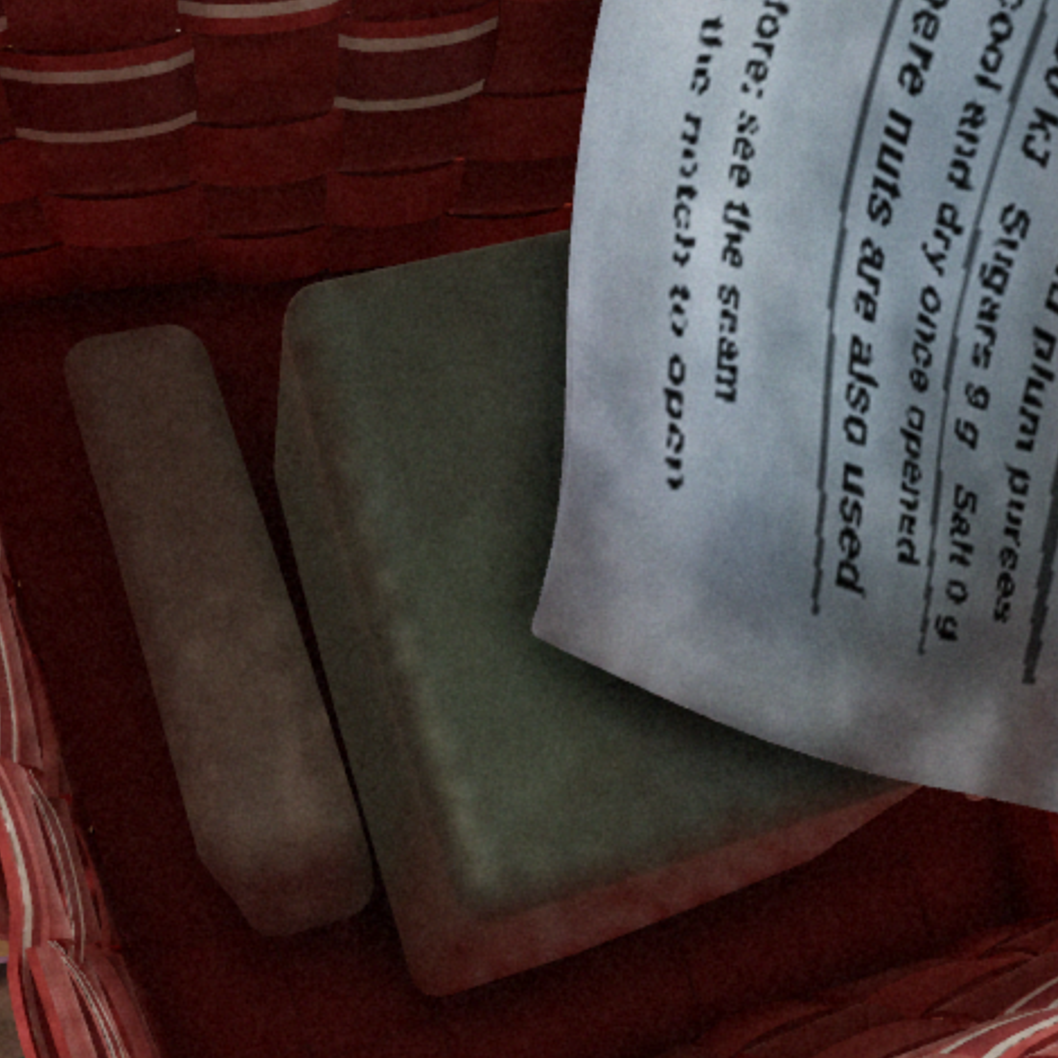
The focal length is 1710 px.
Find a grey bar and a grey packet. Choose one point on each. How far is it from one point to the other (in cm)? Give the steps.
Grey bar: at (274, 867), depth ≈ 16.0 cm
Grey packet: at (995, 292), depth ≈ 15.8 cm
Offset across the image ≈ 8.6 cm
Depth offset = 16.0 - 15.8 = 0.2 cm
Distance = √(offset across the image² + depth offset²) = √(8.6² + 0.2²) = 8.6 cm
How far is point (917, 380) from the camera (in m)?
0.158
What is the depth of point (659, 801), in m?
0.168
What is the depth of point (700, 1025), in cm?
21.0
